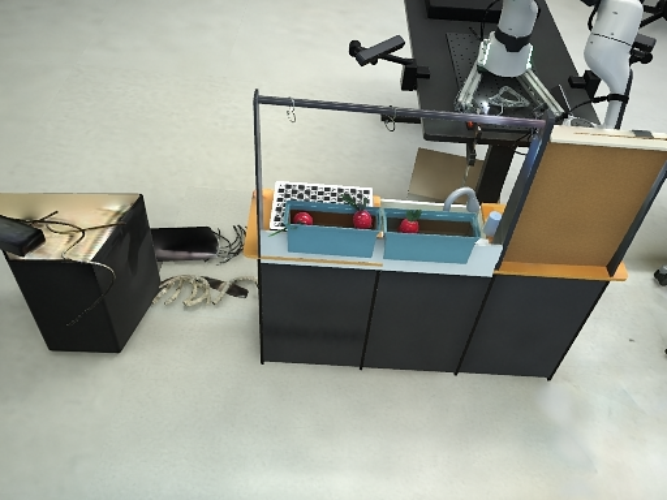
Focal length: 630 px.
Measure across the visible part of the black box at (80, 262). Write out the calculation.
Actual size ~ 54.8 cm
Endpoints: (80, 194), (80, 351)
Apparent size = 351 - 194 = 157 px
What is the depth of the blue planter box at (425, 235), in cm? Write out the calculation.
Actual size ~ 25.5 cm
Endpoints: (383, 233), (479, 239)
Apparent size = sqrt((479 - 383)**2 + (239 - 233)**2) = 96 px
Depth = focal length * actual size / apparent size = 630 * 25.5 / 96 = 167.3 cm
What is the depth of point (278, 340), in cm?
209.7
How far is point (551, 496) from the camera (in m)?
1.955
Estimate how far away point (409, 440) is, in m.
2.048
